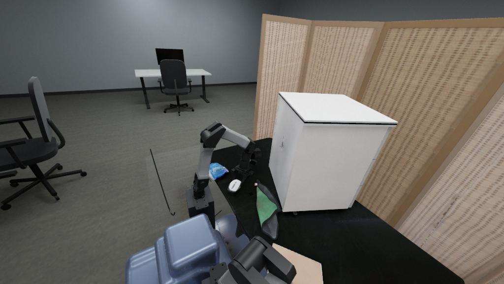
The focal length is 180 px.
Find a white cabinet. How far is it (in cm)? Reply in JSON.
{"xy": [337, 135], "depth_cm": 72.8}
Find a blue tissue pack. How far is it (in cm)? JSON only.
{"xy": [218, 171], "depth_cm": 117.0}
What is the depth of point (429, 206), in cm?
111.8
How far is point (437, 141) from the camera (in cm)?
104.5
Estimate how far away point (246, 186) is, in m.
1.128
